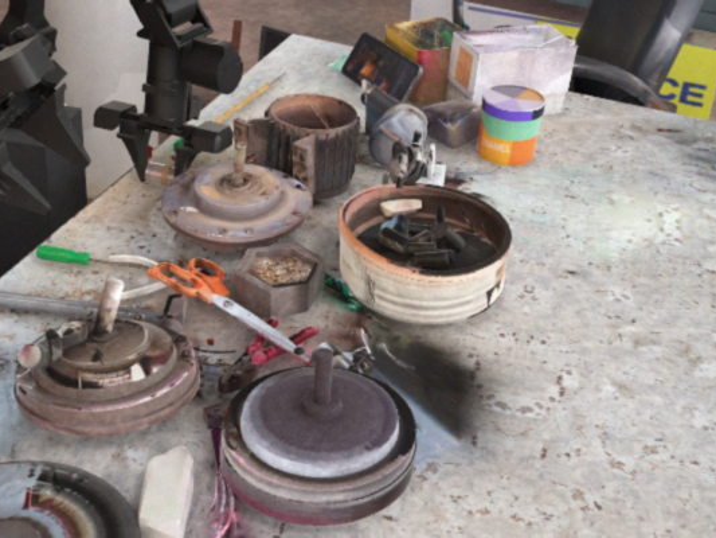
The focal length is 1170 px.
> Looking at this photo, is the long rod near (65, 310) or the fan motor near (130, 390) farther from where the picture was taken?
the long rod
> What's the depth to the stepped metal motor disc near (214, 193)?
1.49 m
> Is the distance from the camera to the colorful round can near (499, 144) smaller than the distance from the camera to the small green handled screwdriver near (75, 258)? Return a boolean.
false
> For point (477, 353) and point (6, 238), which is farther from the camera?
point (6, 238)
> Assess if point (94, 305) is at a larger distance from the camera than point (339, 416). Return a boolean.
true
